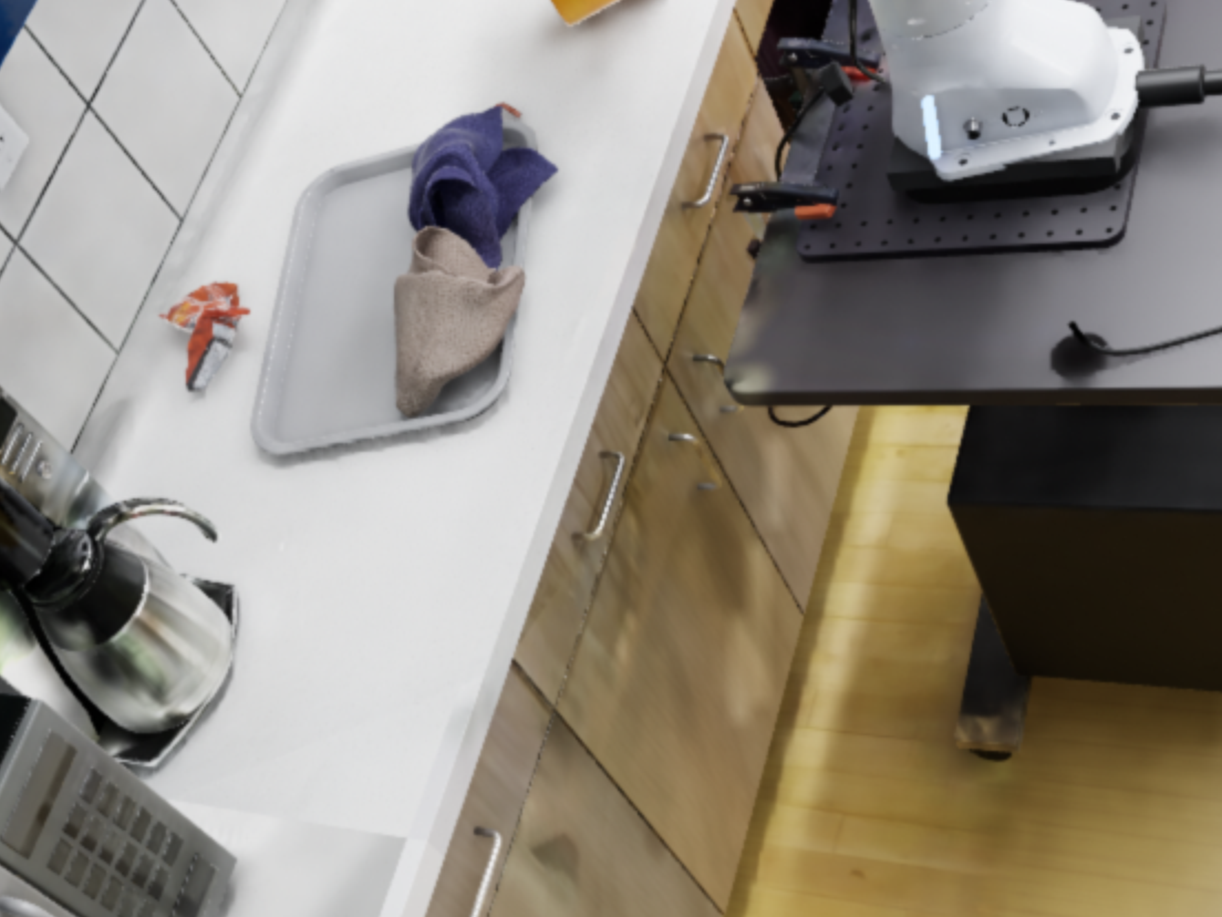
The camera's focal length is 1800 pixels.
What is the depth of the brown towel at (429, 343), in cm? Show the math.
True size ≈ 18.4 cm
Opposite edges: (398, 409), (475, 250)
Apparent size = sqrt((475 - 398)^2 + (409 - 250)^2) = 177 px
Distance from the camera = focal length * true size / apparent size = 1800 * 18.4 / 177 = 187.1 cm
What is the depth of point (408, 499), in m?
1.789
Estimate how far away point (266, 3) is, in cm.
231.7
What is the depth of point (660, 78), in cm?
194.4
